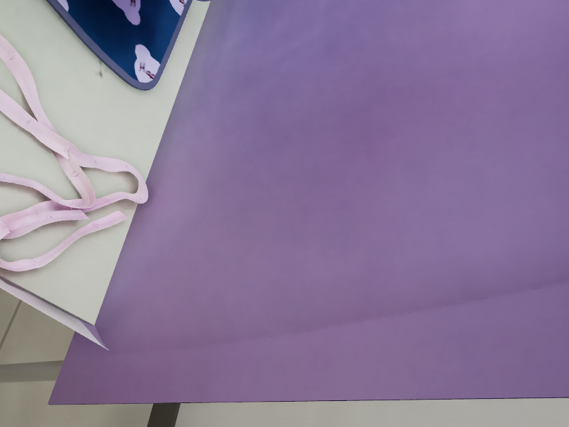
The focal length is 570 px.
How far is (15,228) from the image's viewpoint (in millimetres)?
499

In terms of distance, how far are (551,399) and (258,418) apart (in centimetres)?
65.8

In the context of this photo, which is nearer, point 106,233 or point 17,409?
point 106,233

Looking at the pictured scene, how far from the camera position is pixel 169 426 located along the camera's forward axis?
1490 mm

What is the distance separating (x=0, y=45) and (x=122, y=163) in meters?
0.165

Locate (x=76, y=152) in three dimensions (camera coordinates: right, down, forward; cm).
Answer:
(-20.9, -6.1, 56.5)

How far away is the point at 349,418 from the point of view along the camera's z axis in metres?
1.246

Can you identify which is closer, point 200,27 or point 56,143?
point 56,143

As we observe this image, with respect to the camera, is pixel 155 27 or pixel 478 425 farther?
pixel 478 425

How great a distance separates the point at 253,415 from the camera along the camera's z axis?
4.540 feet

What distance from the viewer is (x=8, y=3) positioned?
54.3 centimetres

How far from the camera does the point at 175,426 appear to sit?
4.906ft

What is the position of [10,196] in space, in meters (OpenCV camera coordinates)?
(-0.248, -0.015, 0.508)

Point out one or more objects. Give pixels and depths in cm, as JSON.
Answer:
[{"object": "pink ribbon", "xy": [49, 212], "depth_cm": 53.0}]

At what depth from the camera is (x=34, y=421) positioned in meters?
1.266

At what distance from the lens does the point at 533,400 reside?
106.9 centimetres

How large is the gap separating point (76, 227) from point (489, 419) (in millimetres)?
887

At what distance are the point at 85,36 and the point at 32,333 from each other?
913 mm
